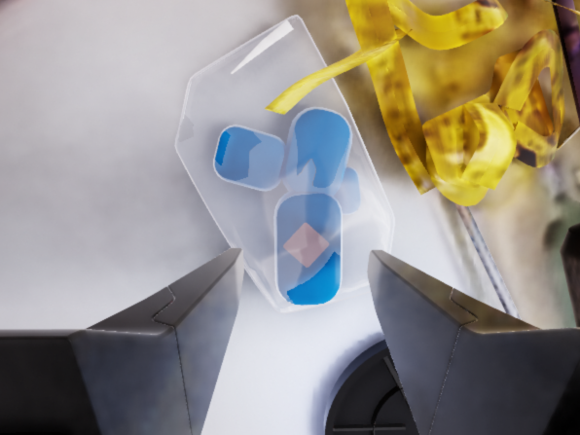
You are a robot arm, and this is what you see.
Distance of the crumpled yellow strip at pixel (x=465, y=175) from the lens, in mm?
100
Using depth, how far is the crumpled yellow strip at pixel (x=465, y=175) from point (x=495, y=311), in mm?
53
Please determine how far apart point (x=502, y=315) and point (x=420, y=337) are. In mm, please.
19
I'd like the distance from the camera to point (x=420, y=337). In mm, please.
72
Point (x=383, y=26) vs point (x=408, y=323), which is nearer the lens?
point (x=408, y=323)
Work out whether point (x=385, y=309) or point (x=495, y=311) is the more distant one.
point (x=385, y=309)
